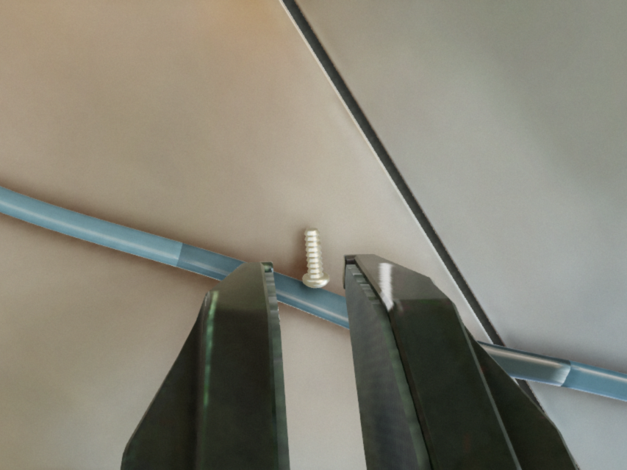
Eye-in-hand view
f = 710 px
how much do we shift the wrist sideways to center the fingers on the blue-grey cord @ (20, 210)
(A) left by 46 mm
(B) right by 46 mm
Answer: (A)
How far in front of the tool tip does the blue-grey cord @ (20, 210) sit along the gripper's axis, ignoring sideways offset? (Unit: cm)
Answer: 0.7 cm.
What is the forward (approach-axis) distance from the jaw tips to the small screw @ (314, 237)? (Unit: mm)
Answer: 8 mm.
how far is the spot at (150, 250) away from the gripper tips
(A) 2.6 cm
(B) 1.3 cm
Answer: (A)
